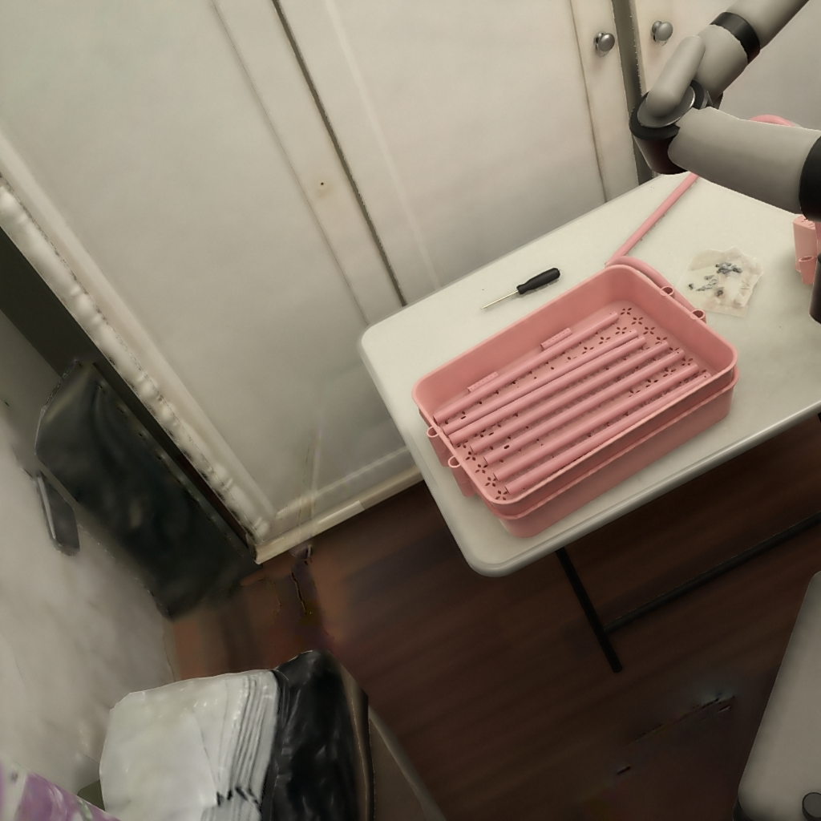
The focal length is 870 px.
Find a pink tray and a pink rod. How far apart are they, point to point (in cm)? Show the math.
Pink tray: at (653, 442), depth ~ 120.9 cm
Pink rod: at (539, 411), depth ~ 130.1 cm
Offset across the image ~ 14.9 cm
Depth offset = 130.1 - 120.9 = 9.2 cm
Distance = sqrt(offset across the image**2 + depth offset**2) = sqrt(14.9**2 + 9.2**2) = 17.5 cm
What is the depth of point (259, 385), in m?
1.811
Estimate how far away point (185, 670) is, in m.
2.107
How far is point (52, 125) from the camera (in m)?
1.355
